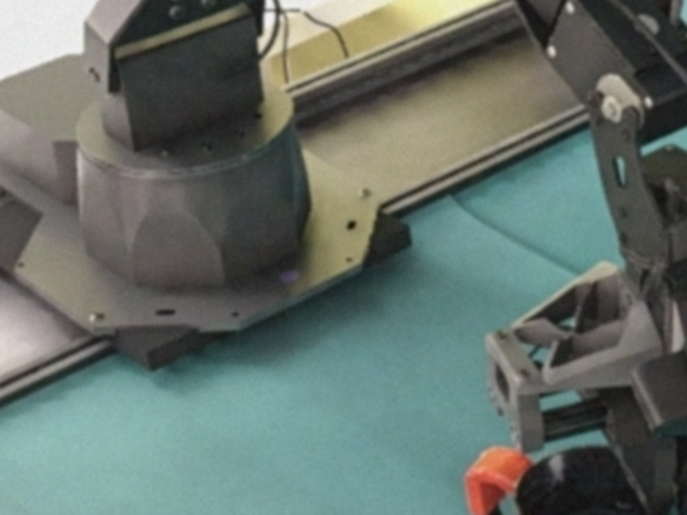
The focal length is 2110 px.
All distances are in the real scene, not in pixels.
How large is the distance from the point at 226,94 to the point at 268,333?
0.452 feet

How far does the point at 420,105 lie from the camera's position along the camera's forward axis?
4.759 feet

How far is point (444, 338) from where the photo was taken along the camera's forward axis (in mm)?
1182

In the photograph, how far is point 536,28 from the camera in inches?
34.04

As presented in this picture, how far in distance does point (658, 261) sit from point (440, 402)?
1.027 feet

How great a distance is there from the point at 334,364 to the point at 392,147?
268 millimetres

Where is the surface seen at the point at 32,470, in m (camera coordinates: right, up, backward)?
(-0.162, -0.111, -1.117)

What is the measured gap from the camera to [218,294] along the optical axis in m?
1.20

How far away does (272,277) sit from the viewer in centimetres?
120.7

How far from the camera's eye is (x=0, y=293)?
4.237 feet

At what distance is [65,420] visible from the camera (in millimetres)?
1154

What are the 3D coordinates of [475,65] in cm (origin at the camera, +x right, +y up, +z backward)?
(9.4, 13.6, -149.6)

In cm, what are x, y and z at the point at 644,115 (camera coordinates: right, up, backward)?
(11.7, 5.5, -81.7)

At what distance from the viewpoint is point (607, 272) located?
89.5cm

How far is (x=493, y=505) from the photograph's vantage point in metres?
0.98

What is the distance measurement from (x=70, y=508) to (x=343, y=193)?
0.29 meters
